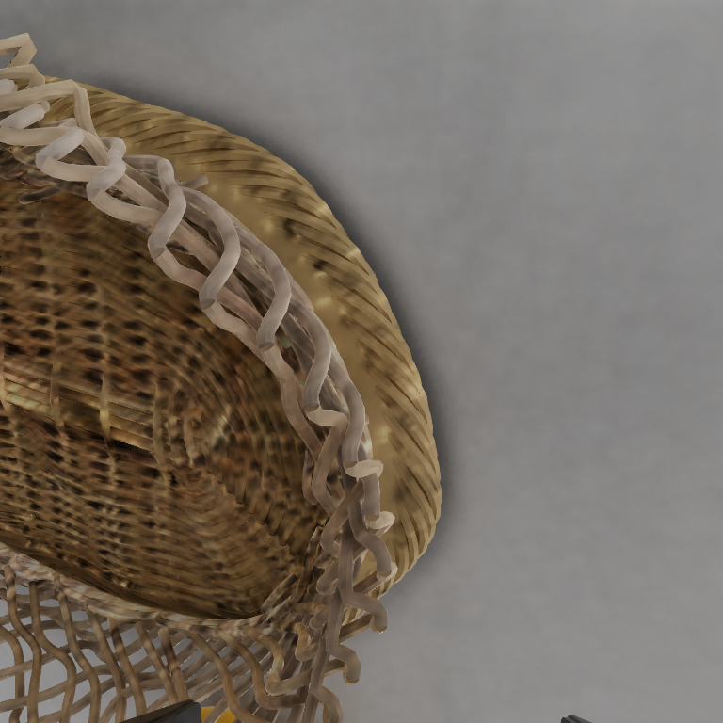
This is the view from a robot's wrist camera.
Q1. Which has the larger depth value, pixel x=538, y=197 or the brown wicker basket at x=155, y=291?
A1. The brown wicker basket at x=155, y=291

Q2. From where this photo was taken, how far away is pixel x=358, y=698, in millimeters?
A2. 283 mm

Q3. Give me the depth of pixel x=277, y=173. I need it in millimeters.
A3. 203 mm

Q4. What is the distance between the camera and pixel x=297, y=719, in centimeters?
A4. 22.0 cm

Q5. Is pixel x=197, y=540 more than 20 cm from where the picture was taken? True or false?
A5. True

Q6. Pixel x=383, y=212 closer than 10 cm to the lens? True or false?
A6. False

